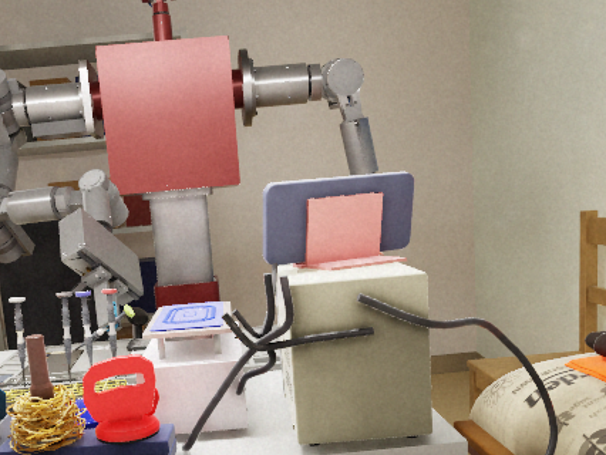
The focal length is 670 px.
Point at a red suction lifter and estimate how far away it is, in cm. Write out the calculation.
Pixel: (121, 414)
Opposite edges: (116, 357), (127, 443)
Apparent span = √((127 - 116)² + (443 - 357)²) = 87 px
Actual span ≈ 7.4 cm
Depth = focal length × actual span / apparent span = 670 × 7.4 / 87 = 57.0 cm
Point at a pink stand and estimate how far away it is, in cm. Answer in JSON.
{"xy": [343, 245], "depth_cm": 67.0}
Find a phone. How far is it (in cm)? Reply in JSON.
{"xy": [280, 198], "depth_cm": 63.1}
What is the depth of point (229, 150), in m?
1.35
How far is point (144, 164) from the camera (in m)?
1.35
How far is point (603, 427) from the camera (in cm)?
64.9
